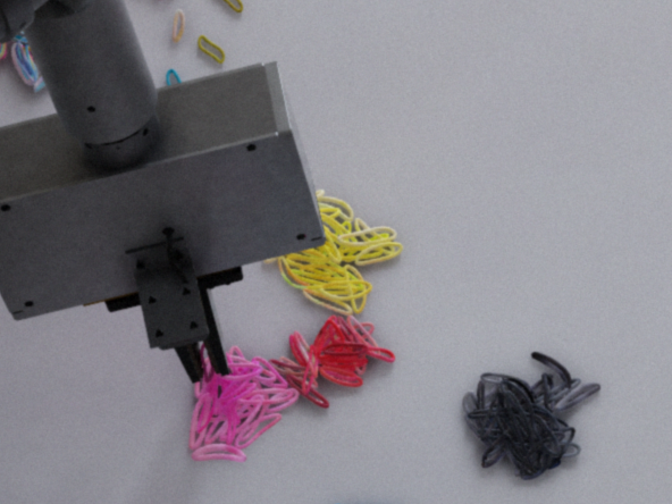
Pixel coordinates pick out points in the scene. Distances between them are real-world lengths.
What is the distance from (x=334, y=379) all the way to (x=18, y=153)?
23.5 cm

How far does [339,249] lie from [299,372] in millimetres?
73

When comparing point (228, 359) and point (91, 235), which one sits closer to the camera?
point (91, 235)

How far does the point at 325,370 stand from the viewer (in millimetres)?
1278

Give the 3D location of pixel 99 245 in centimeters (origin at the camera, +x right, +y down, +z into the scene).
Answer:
(-10.6, -0.3, 113.6)

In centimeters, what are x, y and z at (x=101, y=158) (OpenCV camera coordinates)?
(-10.2, -4.1, 110.0)

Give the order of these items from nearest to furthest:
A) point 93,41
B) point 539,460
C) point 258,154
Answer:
point 93,41 < point 258,154 < point 539,460

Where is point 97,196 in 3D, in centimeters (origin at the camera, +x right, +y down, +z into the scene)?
(-10.4, -2.4, 111.0)

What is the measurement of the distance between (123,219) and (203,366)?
142mm

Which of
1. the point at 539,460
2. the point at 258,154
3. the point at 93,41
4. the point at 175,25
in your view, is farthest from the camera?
the point at 175,25

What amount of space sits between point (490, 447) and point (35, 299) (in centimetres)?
24.9

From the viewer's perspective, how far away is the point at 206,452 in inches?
49.54

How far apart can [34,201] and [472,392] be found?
0.278 meters

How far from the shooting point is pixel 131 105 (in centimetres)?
107.3

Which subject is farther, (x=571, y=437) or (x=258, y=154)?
(x=571, y=437)

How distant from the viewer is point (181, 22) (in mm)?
1360

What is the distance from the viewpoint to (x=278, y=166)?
111.4 cm

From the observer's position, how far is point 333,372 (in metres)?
1.277

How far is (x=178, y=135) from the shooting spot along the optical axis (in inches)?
43.60

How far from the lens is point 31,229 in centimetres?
112.0

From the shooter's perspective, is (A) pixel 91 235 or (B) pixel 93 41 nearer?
(B) pixel 93 41

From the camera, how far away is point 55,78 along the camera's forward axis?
105.6cm
